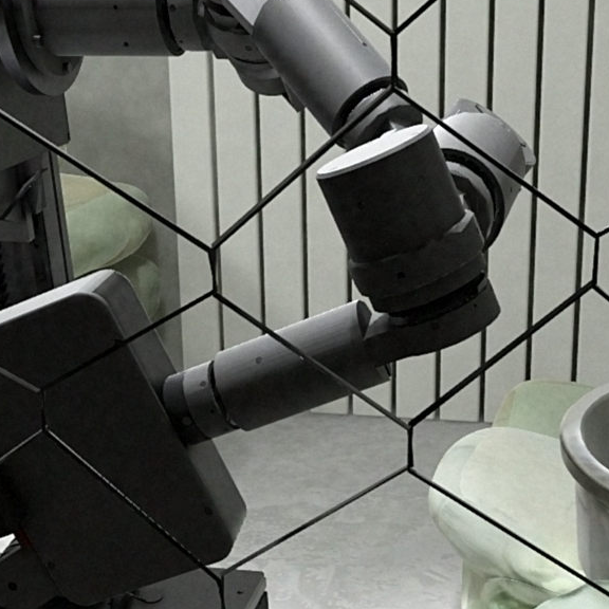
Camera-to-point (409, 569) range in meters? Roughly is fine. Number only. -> 2.41
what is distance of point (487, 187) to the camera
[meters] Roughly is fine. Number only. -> 0.67
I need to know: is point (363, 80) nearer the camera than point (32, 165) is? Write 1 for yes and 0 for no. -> 1
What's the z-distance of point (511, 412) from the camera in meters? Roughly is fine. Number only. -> 2.42
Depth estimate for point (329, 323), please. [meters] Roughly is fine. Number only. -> 0.61
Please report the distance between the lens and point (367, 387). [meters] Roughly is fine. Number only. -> 0.62
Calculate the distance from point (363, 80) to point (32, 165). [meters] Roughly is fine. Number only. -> 0.58
